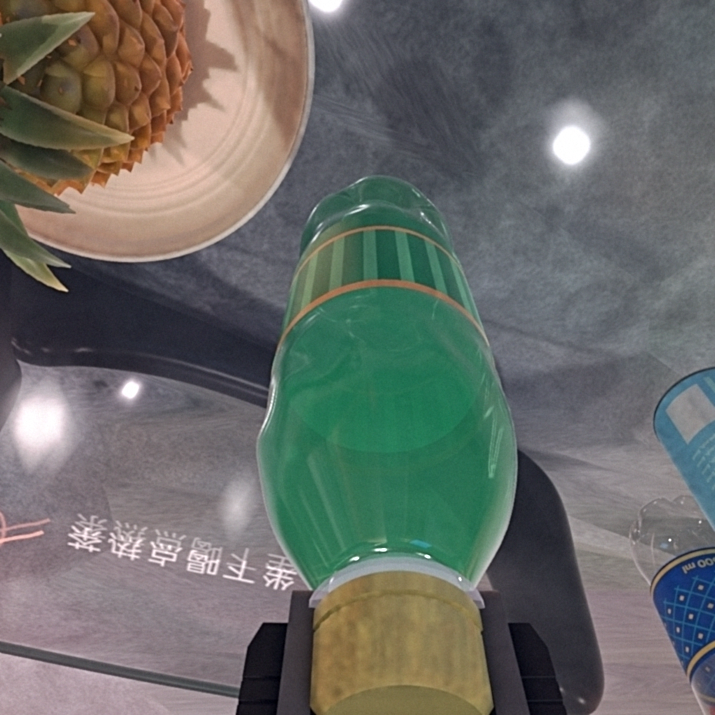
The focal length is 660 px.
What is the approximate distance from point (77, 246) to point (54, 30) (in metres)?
0.183

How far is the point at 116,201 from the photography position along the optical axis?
1.118ft

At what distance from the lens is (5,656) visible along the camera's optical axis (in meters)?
1.158

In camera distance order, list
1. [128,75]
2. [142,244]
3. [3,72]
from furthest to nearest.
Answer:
[142,244] > [128,75] > [3,72]

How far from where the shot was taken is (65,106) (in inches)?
7.96

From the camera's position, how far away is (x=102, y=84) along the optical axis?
8.26 inches

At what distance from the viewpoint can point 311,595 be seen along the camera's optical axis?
0.118 m

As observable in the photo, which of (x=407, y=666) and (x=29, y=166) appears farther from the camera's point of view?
(x=29, y=166)

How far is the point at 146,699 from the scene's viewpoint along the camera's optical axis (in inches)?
48.10

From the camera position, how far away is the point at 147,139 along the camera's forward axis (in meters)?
0.254

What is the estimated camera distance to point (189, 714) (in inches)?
49.02

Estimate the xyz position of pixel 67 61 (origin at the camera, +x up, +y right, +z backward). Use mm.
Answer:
(91, -89, -201)

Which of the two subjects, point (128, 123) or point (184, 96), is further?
point (184, 96)

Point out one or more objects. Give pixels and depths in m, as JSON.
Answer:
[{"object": "green soda bottle", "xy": [373, 306], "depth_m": 0.163}]

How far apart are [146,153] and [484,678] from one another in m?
0.300

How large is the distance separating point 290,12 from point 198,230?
0.369 feet

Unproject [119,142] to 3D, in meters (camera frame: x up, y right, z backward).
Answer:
(0.060, -0.067, -0.185)

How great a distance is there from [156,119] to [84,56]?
0.199 ft
